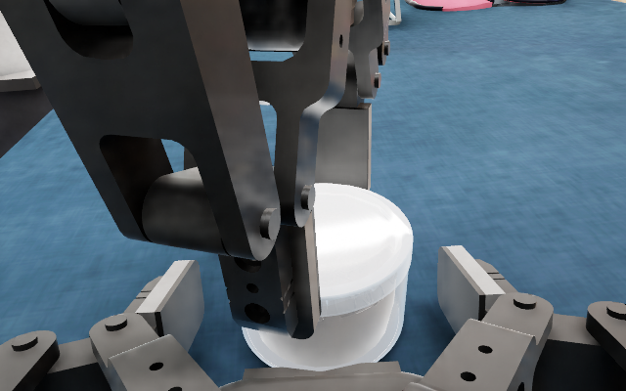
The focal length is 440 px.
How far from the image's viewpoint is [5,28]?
430mm

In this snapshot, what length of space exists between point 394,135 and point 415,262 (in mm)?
127

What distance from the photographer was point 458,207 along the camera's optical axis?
21.2 centimetres

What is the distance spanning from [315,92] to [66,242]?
0.176 meters

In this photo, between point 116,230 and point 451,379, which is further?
point 116,230

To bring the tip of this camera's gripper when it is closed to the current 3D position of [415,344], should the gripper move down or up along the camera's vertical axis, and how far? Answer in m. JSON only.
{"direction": "down", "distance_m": 0.022}

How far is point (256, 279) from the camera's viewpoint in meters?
0.096

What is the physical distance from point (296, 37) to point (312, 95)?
0.052ft

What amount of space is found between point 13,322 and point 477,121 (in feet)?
0.914

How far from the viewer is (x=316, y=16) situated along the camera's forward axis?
77 millimetres

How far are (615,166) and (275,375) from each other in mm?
233

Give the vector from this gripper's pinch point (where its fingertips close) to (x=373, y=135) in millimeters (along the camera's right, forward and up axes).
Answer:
(37, 135, 67)

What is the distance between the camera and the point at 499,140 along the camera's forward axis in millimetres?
272

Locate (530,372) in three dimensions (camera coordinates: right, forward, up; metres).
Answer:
(0.042, 0.085, -0.034)

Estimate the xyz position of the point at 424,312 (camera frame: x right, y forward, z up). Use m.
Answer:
(0.040, 0.157, -0.042)

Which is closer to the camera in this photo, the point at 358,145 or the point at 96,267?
the point at 358,145

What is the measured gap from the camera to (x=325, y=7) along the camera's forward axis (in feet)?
0.249

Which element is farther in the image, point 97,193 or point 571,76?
point 571,76

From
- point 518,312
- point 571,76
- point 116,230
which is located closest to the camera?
point 518,312

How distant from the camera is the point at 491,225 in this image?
0.198 meters

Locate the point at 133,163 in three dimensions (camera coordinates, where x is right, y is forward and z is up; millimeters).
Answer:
(-28, 68, 5)

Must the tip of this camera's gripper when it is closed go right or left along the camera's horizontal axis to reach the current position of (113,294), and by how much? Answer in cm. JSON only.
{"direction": "left", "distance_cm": 8.1}

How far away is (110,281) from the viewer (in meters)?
0.181

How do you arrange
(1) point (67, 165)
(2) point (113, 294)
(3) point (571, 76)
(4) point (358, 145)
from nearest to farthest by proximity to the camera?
(4) point (358, 145) → (2) point (113, 294) → (1) point (67, 165) → (3) point (571, 76)

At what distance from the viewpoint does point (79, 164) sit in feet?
0.905

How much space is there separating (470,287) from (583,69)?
353 millimetres

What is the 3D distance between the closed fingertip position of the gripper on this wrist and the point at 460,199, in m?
0.098
